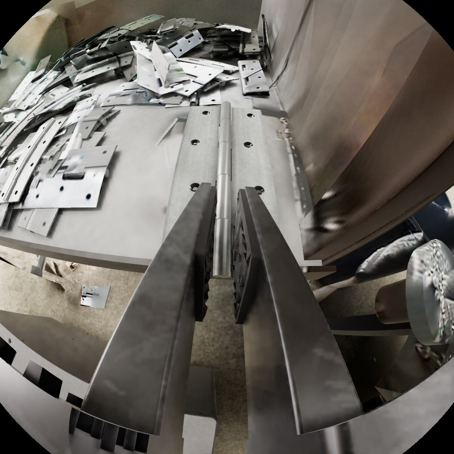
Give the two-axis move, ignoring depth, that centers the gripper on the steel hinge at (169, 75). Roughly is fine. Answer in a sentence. Move the gripper 8 cm left and 12 cm up.
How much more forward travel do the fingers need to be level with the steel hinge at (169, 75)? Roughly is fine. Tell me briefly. 20 cm or so.
